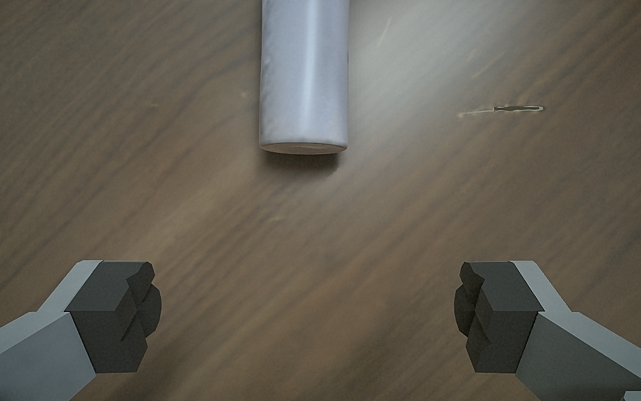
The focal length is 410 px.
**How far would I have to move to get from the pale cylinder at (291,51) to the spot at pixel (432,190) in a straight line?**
82mm

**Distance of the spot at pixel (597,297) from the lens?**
173mm

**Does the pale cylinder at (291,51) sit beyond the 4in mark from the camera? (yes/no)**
yes

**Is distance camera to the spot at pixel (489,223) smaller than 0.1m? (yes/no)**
no

